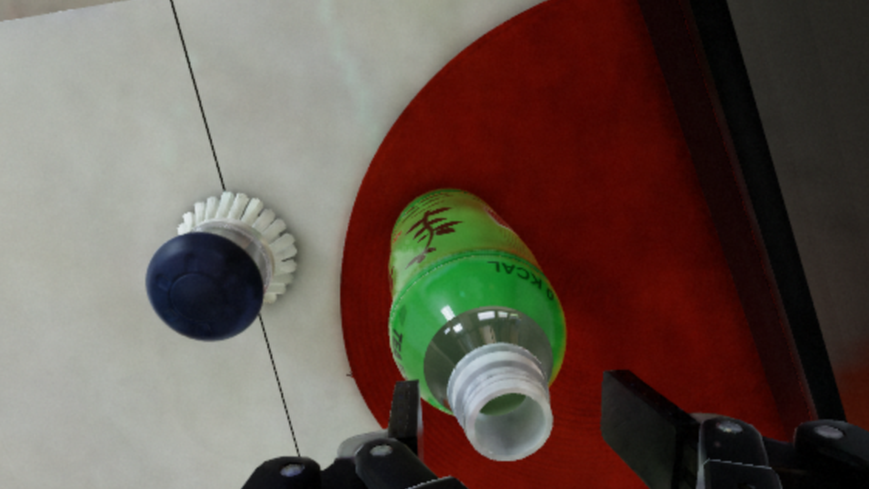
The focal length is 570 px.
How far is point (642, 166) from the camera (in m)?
0.342
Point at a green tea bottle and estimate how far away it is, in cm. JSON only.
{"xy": [456, 345], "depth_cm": 18.5}
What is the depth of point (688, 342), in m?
0.388
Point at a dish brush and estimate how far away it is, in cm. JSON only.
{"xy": [240, 273], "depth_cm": 28.0}
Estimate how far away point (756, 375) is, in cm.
40.1
